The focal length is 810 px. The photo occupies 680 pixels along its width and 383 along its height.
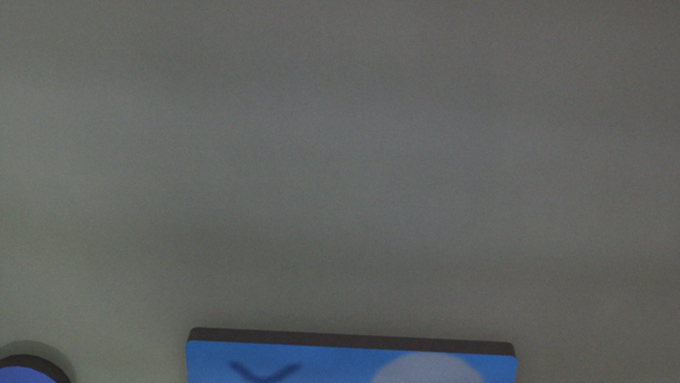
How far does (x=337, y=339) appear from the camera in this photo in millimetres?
98

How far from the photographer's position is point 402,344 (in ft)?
0.321

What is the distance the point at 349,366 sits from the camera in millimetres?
98

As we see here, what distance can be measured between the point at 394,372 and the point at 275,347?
0.048ft

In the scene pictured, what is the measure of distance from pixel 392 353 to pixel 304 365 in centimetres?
1.1

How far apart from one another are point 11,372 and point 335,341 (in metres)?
0.047

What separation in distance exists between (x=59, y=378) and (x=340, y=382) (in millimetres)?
41

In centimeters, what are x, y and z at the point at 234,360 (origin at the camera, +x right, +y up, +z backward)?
(-1.3, -2.0, -9.8)

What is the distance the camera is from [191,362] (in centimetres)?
9.9

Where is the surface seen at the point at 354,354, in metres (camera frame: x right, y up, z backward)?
(0.002, -0.019, -0.097)

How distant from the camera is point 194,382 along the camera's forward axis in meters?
0.100

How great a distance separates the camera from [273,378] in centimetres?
10.0

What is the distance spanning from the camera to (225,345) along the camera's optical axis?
0.097 meters

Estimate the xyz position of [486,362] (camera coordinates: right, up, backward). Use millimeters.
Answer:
(17, -20, -97)

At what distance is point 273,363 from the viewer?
0.323 ft

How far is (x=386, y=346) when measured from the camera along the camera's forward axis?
0.097 meters
